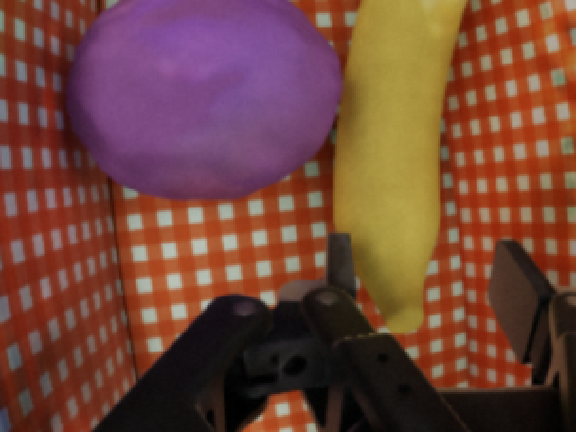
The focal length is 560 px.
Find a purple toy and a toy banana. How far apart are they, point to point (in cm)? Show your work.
Purple toy: at (139, 78), depth ≈ 12.9 cm
Toy banana: at (376, 110), depth ≈ 17.3 cm
Offset across the image ≈ 6.1 cm
Depth offset = 17.3 - 12.9 = 4.4 cm
Distance = √(offset across the image² + depth offset²) = √(6.1² + 4.4²) = 7.5 cm
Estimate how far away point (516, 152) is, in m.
0.181
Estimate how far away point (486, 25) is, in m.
0.183
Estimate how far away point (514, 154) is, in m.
0.182
